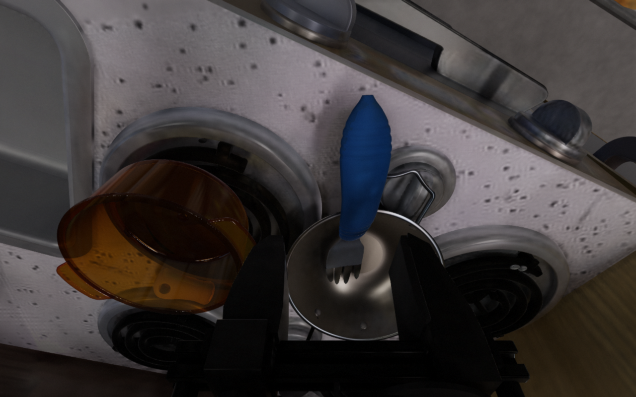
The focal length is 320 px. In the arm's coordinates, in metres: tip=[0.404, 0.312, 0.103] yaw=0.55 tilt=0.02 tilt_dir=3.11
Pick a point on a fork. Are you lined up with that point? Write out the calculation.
Fork: pixel (372, 139)
Going straight down, the gripper lands at: (335, 159)
Offset right in the picture ≈ 0.013 m
Offset up in the picture ≈ 0.031 m
Picture right, in the arm's axes = (cos(yaw), sin(yaw)) = (cos(0.55), sin(0.55)) = (0.853, 0.523)
Picture up, in the arm's axes = (-sin(yaw), cos(yaw)) = (-0.523, 0.853)
Move = offset right × picture right + offset up × picture up = 0.013 × (0.853, 0.523) + 0.031 × (-0.523, 0.853) = (-0.005, 0.033) m
New position = tip + move = (0.404, 0.312) + (-0.005, 0.033) = (0.399, 0.345) m
Length of the move = √((-0.005)² + 0.033²) = 0.033 m
Lined up (within 0.02 m)? 0.033 ≥ 0.02, so no
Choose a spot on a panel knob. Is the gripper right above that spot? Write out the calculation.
Panel knob: pixel (549, 127)
Going straight down, the gripper lands at: (335, 159)
Offset right in the picture ≈ 0.157 m
Offset up in the picture ≈ -0.007 m (measured parallel to the ground, though from here the point appears above the landing spot)
Picture right, in the arm's axes = (cos(yaw), sin(yaw)) = (cos(0.55), sin(0.55)) = (0.853, 0.523)
Picture up, in the arm's axes = (-sin(yaw), cos(yaw)) = (-0.523, 0.853)
Move = offset right × picture right + offset up × picture up = 0.157 × (0.853, 0.523) + (-0.007) × (-0.523, 0.853) = (0.138, 0.076) m
New position = tip + move = (0.404, 0.312) + (0.138, 0.076) = (0.542, 0.388) m
Length of the move = √(0.138² + 0.076²) = 0.158 m
Lined up (within 0.02 m)? 0.158 ≥ 0.02, so no
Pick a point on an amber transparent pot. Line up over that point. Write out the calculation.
Amber transparent pot: pixel (171, 238)
Going straight down, the gripper lands at: (335, 159)
Offset right in the picture ≈ -0.100 m
Offset up in the picture ≈ -0.045 m
Picture right, in the arm's axes = (cos(yaw), sin(yaw)) = (cos(0.55), sin(0.55)) = (0.853, 0.523)
Picture up, in the arm's axes = (-sin(yaw), cos(yaw)) = (-0.523, 0.853)
Move = offset right × picture right + offset up × picture up = -0.100 × (0.853, 0.523) + (-0.045) × (-0.523, 0.853) = (-0.062, -0.091) m
New position = tip + move = (0.404, 0.312) + (-0.062, -0.091) = (0.342, 0.221) m
Length of the move = √((-0.062)² + (-0.091)²) = 0.110 m
Lined up before the move (within 0.02 m)? 0.110 ≥ 0.02, so no
